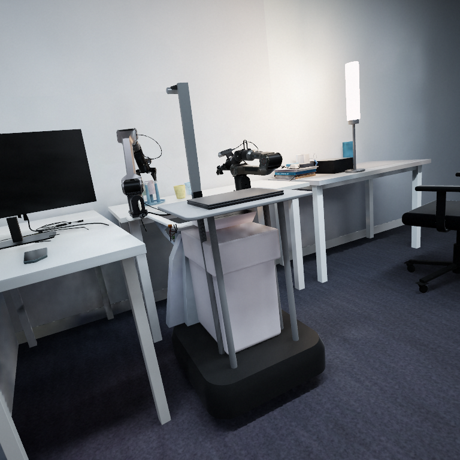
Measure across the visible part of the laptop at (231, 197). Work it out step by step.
Actual span ≈ 34.1 cm
Edge pixels: (193, 205), (279, 189)
Span in pixels = √((279 - 193)² + (205 - 189)²) = 87 px
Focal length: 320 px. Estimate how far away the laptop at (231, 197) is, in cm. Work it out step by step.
Depth = focal length × actual span / span in pixels = 320 × 34.1 / 87 = 125.4 cm
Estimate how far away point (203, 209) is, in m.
1.124
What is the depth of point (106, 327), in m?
2.073
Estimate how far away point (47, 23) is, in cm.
180.8
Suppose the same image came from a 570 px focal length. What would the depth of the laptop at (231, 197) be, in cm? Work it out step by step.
Depth = focal length × actual span / span in pixels = 570 × 34.1 / 87 = 223.4 cm
